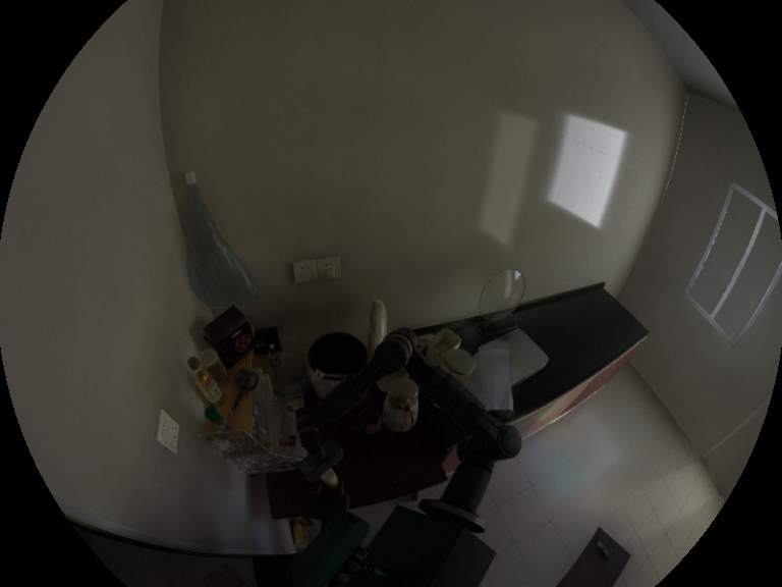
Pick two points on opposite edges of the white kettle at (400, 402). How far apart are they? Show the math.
Physical span ≈ 12.7 cm
Edges: (384, 402), (418, 402)
Span in the image = 418 − 384 = 34 px
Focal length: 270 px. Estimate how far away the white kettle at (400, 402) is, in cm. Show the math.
Depth = focal length × physical span / span in the image = 270 × 12.7 / 34 = 100.9 cm
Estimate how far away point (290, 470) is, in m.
0.85
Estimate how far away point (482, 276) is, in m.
1.29
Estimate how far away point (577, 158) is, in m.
1.01
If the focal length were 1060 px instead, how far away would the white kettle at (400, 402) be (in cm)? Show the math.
Depth = focal length × physical span / span in the image = 1060 × 12.7 / 34 = 395.9 cm
